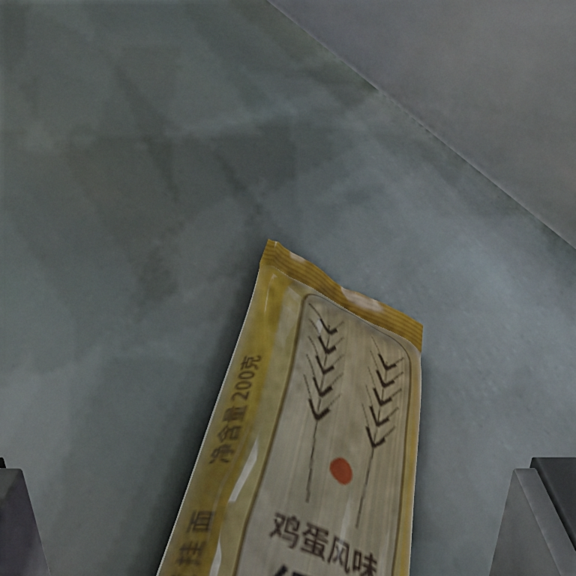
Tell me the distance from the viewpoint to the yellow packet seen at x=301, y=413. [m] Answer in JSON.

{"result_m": 0.207}

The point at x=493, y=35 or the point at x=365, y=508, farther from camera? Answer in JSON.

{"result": "point at x=493, y=35"}

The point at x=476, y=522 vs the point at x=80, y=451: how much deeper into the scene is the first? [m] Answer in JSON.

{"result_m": 0.036}

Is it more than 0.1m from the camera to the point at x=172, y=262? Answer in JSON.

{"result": true}

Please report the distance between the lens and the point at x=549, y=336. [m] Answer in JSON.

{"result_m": 0.322}

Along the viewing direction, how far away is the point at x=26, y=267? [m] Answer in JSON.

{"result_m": 0.237}

